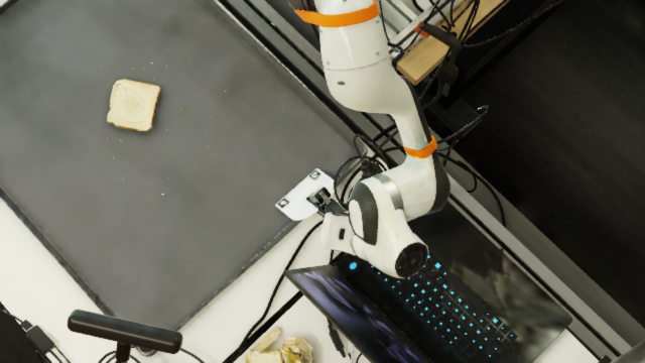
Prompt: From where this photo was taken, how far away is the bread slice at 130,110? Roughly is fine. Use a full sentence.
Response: Seen from the camera, the bread slice at 130,110 lies at a depth of 7 ft.

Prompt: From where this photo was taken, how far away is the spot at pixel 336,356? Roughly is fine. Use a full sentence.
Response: Seen from the camera, the spot at pixel 336,356 lies at a depth of 7 ft.

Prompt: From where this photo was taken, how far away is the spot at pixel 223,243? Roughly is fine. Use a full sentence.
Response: Seen from the camera, the spot at pixel 223,243 lies at a depth of 7 ft.

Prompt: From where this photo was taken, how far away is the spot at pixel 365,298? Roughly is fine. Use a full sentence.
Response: Seen from the camera, the spot at pixel 365,298 lies at a depth of 7 ft.

